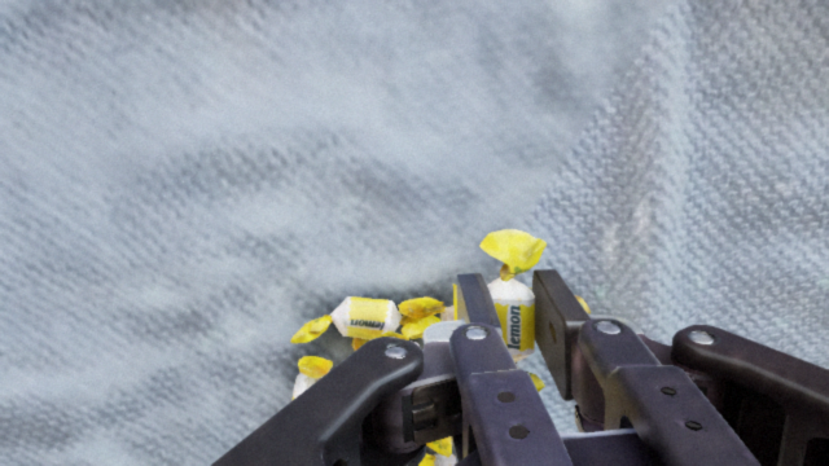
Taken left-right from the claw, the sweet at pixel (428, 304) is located 0.022 meters to the left.
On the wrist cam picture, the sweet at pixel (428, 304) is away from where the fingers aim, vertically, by 0.018 meters down.
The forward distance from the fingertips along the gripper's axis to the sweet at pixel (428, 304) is 0.035 meters.
